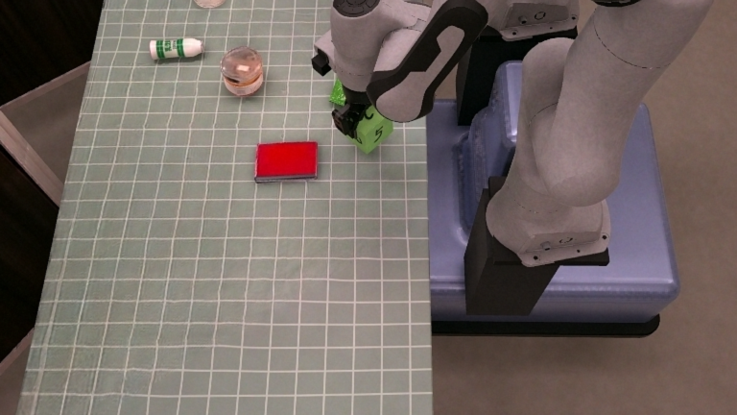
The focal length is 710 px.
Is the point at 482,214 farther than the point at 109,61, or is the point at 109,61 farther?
the point at 109,61

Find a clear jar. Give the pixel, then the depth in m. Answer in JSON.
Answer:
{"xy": [244, 88], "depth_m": 1.420}

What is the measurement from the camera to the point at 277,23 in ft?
5.024

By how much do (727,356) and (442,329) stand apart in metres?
0.805

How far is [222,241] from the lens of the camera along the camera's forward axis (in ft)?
4.314

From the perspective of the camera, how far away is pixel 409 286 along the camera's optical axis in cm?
127.2

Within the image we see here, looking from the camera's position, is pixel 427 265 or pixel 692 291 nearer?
pixel 427 265

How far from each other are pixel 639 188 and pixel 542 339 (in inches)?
19.70

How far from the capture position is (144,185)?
4.486 feet

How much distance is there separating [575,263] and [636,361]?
81.6 centimetres

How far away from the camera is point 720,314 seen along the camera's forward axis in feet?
6.530

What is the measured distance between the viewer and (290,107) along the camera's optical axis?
143.9cm

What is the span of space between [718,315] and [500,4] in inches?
58.47

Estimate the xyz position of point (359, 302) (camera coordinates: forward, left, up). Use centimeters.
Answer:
(126.1, 1.6, -16.7)

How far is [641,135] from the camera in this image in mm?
1808

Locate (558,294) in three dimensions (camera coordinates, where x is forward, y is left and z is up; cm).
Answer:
(164.8, -43.9, -20.0)

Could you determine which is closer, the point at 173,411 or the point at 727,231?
the point at 173,411

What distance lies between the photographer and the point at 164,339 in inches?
48.72
